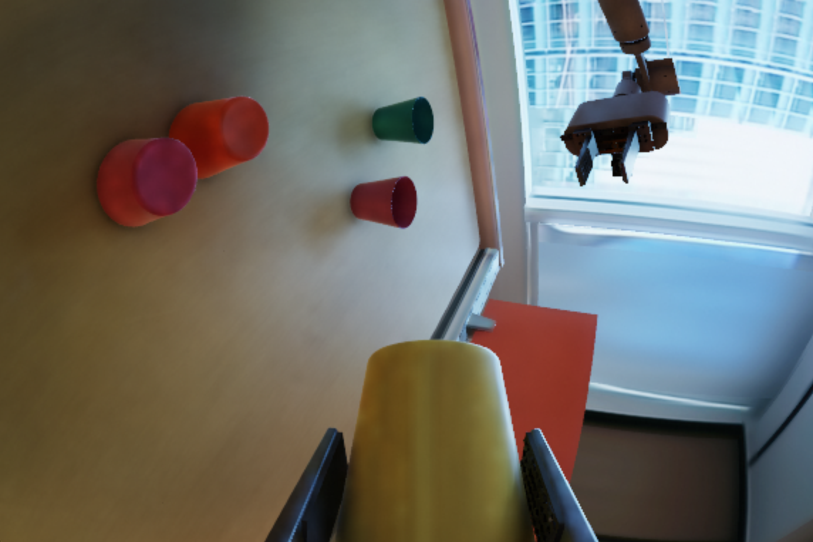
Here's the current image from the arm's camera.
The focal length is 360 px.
To fit around the pink plastic cup at (x=368, y=202), the fingers should spread 6 cm.
Between the orange red plastic cup at (x=222, y=130) and the pinkish red plastic cup at (x=154, y=191), the distance is 7 cm.
The length of the pink plastic cup at (x=368, y=202) is about 10 cm.
Relative to the camera, the pink plastic cup at (x=368, y=202) sits at a depth of 50 cm.
The nearer to the camera, of the pinkish red plastic cup at (x=154, y=191) and the teal plastic cup at (x=410, y=127), is the pinkish red plastic cup.
